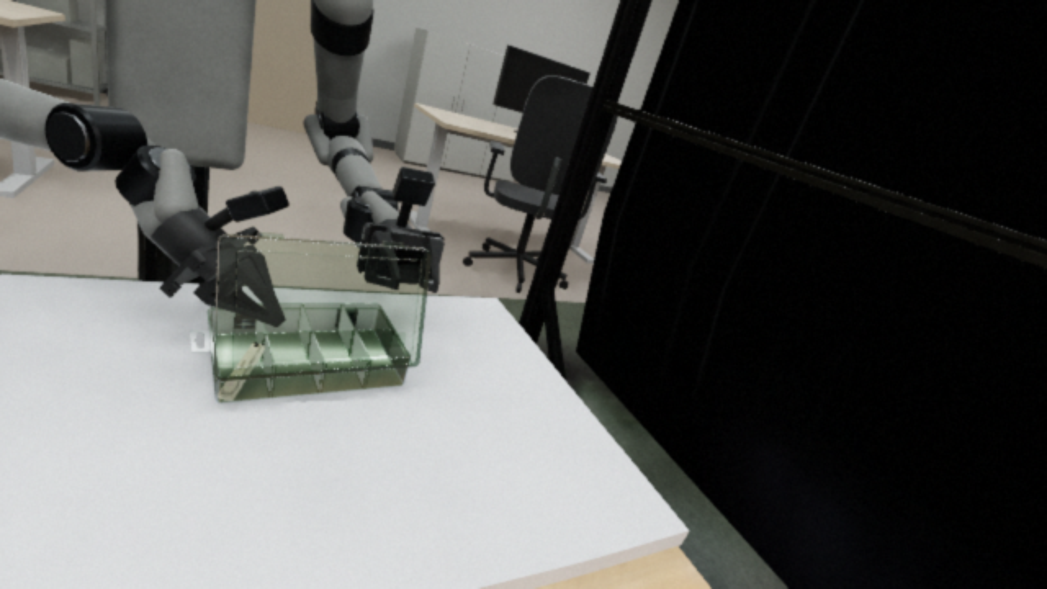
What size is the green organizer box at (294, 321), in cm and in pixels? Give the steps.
Physical span ≈ 24.7 cm
Edge pixels: (208, 315), (423, 331)
Apparent span = sqrt((423 - 208)^2 + (331 - 315)^2) = 216 px
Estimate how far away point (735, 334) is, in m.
1.480
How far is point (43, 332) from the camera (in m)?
0.511
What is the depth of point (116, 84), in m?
0.682
